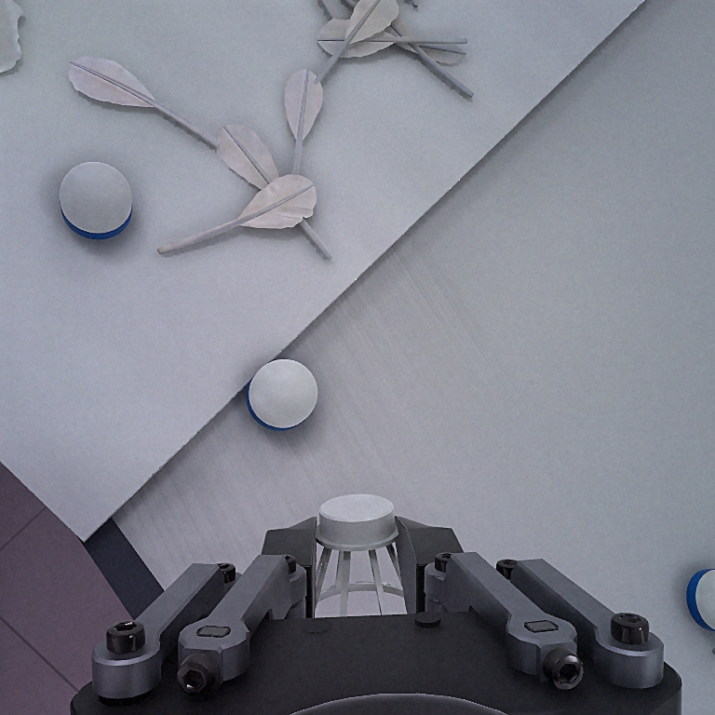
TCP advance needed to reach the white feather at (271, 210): 10 centimetres.
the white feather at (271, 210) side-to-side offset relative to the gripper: Left: 3 centimetres.
